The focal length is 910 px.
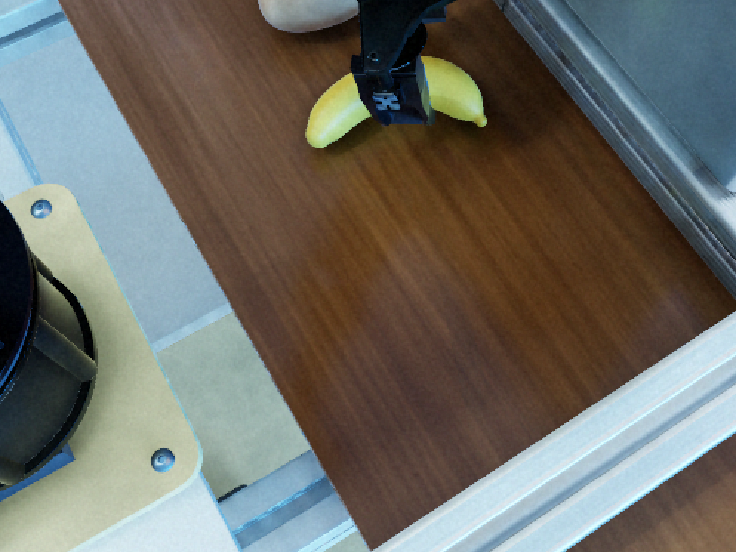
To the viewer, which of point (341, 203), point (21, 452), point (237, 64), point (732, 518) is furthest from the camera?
point (237, 64)

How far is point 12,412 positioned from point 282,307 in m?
0.153

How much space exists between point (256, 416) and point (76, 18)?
0.608 m

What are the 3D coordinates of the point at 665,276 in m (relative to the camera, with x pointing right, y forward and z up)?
(0.141, 0.427, 0.000)

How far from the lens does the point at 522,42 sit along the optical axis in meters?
0.481

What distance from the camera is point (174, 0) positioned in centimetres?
49.7

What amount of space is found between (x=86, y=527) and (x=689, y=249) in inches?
11.47

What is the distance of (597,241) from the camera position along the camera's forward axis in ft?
1.427

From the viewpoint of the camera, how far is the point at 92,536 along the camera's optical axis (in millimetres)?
335

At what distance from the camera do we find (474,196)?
44.6 cm

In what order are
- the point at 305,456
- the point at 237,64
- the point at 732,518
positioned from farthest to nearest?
the point at 237,64
the point at 305,456
the point at 732,518

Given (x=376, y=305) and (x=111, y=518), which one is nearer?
(x=111, y=518)

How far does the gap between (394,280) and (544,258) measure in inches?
2.84

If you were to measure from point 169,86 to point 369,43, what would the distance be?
5.69 inches

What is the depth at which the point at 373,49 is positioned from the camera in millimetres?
373

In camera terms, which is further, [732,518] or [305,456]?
[305,456]

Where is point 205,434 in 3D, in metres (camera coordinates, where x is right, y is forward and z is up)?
(-0.179, 1.019, -0.174)

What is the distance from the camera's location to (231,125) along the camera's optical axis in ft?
1.528

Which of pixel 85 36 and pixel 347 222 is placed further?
pixel 85 36

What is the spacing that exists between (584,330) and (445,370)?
0.067 m

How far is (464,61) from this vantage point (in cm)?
47.7

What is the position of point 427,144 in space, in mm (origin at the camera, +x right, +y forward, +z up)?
(30, 458, 66)

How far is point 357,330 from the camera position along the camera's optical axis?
42.1 cm
